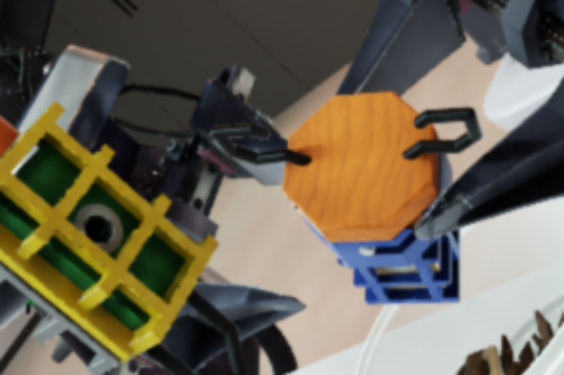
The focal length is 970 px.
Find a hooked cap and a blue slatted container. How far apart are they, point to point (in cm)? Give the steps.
Hooked cap: at (379, 144), depth ~ 32.7 cm
Blue slatted container: at (413, 247), depth ~ 33.3 cm
Offset in the image plane ~ 3.7 cm
Depth offset = 33.3 - 32.7 = 0.6 cm
Straight-line distance = sqrt(offset in the image plane**2 + depth offset**2) = sqrt(3.7**2 + 0.6**2) = 3.7 cm
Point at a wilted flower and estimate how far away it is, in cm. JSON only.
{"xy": [485, 360], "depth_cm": 49.1}
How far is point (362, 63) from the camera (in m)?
0.36
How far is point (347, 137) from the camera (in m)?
0.33
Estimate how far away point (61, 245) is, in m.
0.26
